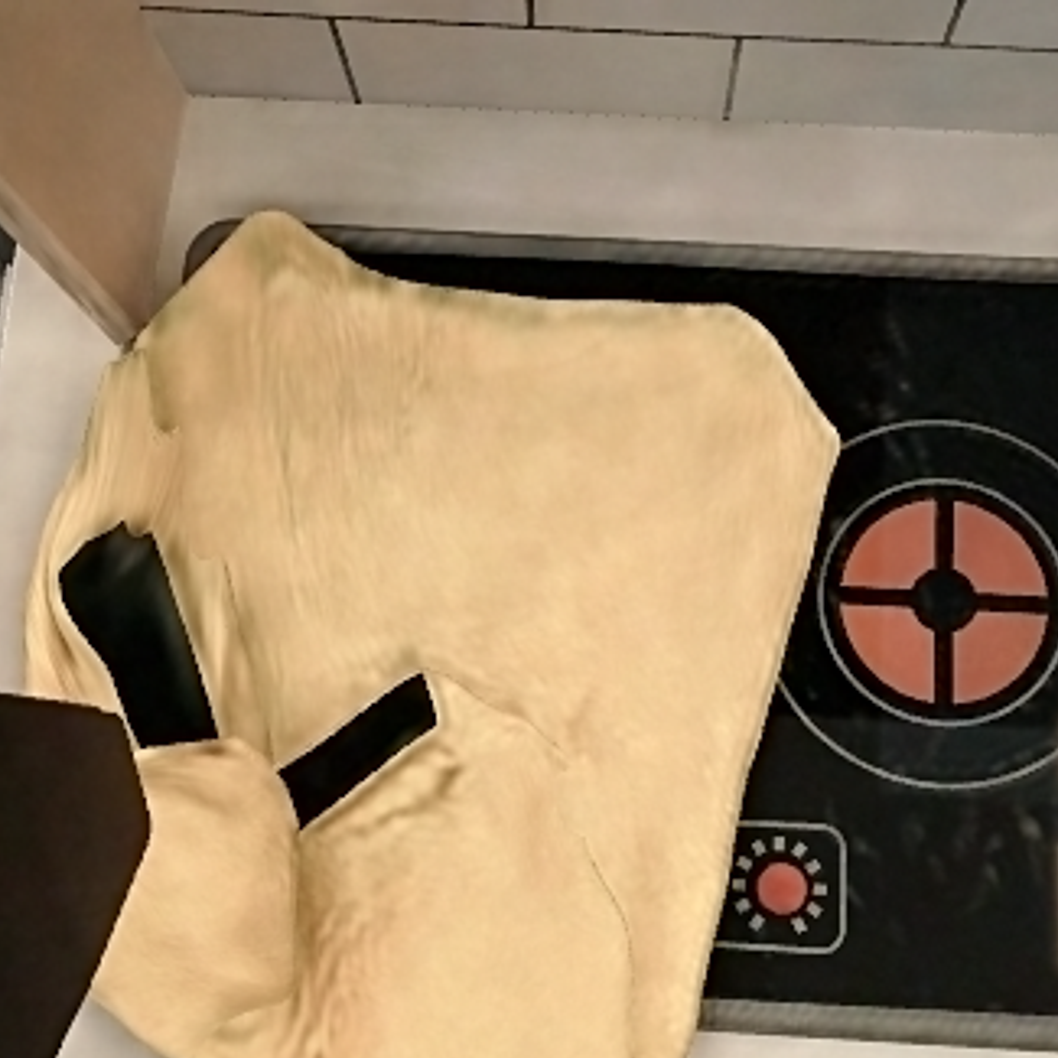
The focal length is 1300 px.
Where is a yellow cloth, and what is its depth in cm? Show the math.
Position in the image: (421, 815)
Edge pixels: (23, 615), (742, 793)
Apparent size = √((742 − 23)² + (793 − 615)²) = 741 px
True size ≈ 17.2 cm
Distance from the camera = focal length × true size ÷ apparent size = 1300 × 17.2 ÷ 741 = 30.2 cm
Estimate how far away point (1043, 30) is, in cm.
30.4
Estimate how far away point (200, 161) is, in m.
0.346
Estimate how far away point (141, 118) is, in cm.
32.1
